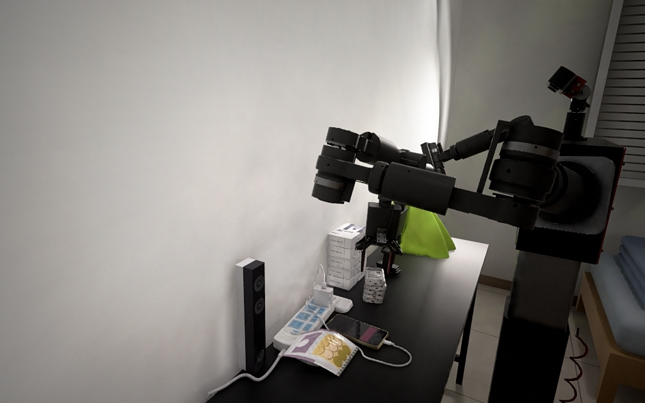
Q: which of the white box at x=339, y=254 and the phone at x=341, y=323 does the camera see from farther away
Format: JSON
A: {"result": "white box"}
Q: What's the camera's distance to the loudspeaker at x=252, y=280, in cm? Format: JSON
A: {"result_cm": 77.8}
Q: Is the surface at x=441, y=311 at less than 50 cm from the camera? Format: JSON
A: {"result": false}
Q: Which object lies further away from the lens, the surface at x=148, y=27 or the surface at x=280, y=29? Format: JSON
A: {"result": "surface at x=280, y=29"}
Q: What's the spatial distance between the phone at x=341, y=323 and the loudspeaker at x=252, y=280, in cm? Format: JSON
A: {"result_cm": 36.4}
